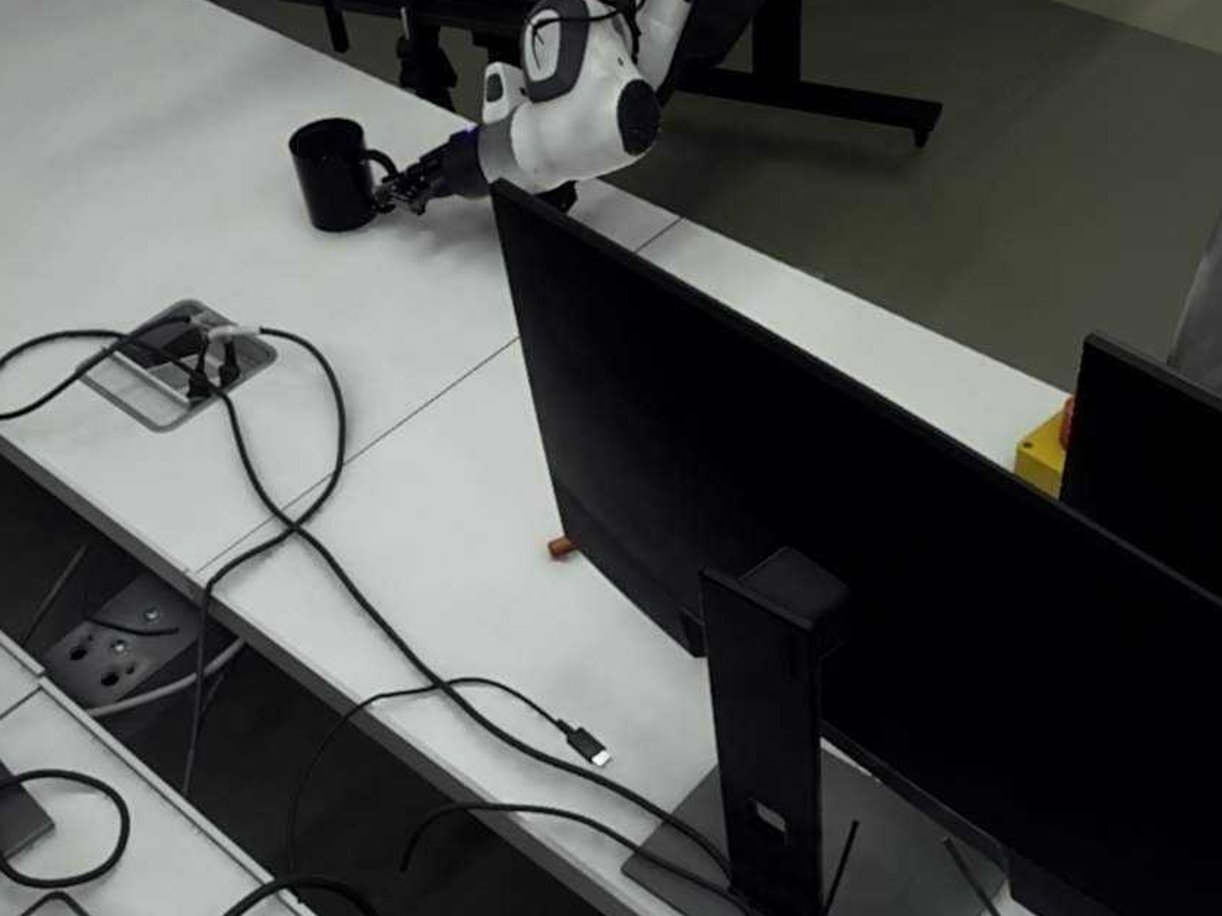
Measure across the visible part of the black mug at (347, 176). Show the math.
Actual size ≈ 12.2 cm
Edge pixels: (331, 117), (362, 226)
Size in the image = sqrt((362 - 331)^2 + (226 - 117)^2) = 113 px
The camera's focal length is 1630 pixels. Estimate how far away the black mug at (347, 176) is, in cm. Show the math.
Distance = focal length * actual size / size in the image = 1630 * 12.2 / 113 = 176.0 cm
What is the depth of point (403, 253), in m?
1.777
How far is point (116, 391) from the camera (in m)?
1.653
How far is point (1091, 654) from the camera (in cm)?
80.0
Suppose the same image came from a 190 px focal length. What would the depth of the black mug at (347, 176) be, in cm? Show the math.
Distance = focal length * actual size / size in the image = 190 * 12.2 / 113 = 20.5 cm
